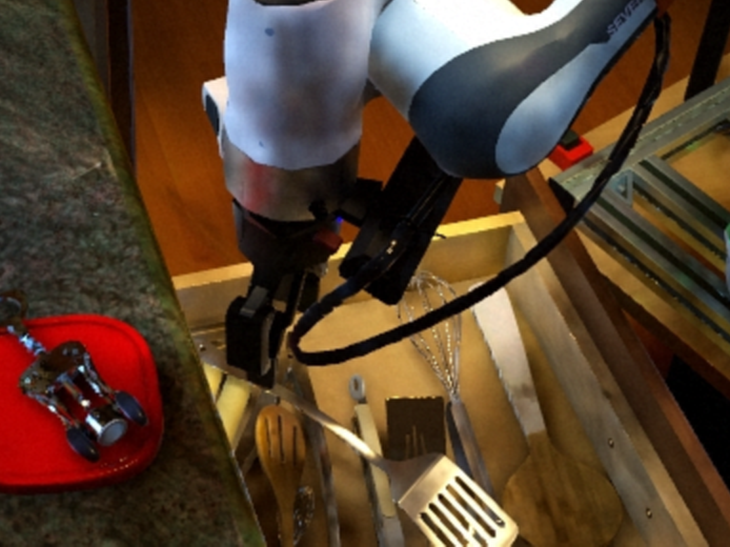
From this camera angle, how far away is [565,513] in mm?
1451

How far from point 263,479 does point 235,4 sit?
0.58 m

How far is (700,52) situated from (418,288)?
44.8 cm

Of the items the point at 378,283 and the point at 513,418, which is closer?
the point at 378,283

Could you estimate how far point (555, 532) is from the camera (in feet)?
4.71

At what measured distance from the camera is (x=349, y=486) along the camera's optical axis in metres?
1.46

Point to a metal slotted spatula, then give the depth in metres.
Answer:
(433, 469), 1.424 metres

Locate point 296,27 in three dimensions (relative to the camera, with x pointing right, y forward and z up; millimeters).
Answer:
(-39, 962, 140)

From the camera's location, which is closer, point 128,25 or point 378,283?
point 378,283

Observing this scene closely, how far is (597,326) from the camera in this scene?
149.3 centimetres

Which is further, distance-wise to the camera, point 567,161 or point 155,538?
point 567,161

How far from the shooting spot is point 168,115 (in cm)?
289.4

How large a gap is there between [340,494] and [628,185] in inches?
19.36

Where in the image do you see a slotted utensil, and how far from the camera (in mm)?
[385,507], 1410 mm

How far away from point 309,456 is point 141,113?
4.973 ft

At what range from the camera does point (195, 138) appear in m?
2.86

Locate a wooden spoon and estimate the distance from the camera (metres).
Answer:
[279, 473], 1.423 metres

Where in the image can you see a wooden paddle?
(586,506)

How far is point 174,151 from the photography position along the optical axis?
2834 mm

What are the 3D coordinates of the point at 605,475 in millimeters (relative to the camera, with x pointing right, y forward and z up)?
(212, 1492, -178)

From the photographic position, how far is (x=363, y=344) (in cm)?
104.2
